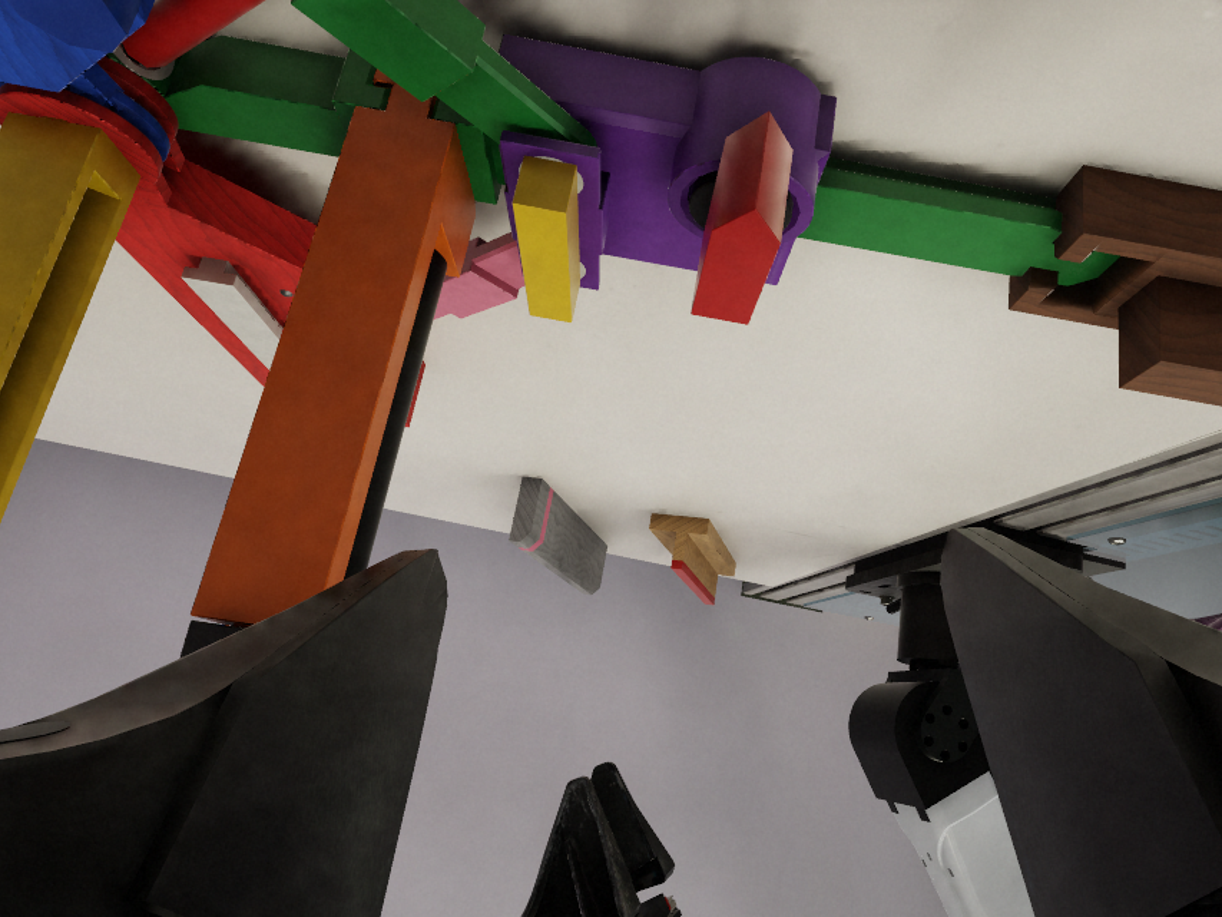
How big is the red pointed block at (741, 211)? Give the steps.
Real size: about 4.5 cm
Edges: (740, 128), (743, 323)
Size in the image = sqrt((743 - 740)^2 + (323 - 128)^2) = 195 px
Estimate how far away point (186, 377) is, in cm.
47.8
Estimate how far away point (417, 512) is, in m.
0.729
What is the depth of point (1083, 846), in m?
0.100
